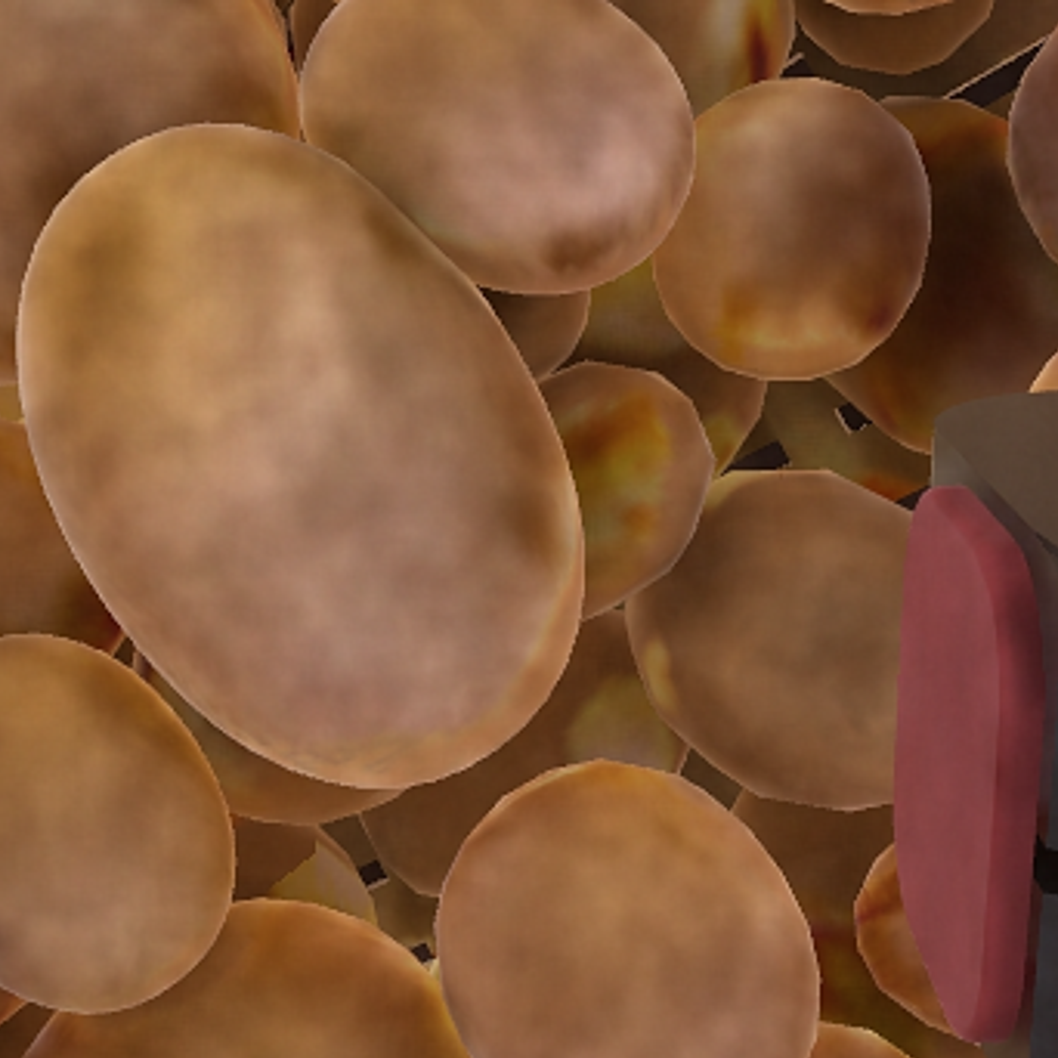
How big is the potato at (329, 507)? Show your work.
Physical size ≈ 7.7 cm
Edge pixels: (109, 155), (485, 756)
Apparent size = √((485 − 109)² + (756 − 155)²) = 709 px
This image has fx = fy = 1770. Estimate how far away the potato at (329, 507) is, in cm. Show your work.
Distance from the camera = focal length × physical size / apparent size = 1770 × 7.7 / 709 = 19.2 cm
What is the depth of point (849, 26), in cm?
24.9
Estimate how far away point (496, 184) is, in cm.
17.8
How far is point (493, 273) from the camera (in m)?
0.188
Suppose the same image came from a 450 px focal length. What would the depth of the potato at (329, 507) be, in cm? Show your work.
Distance from the camera = focal length × physical size / apparent size = 450 × 7.7 / 709 = 4.9 cm
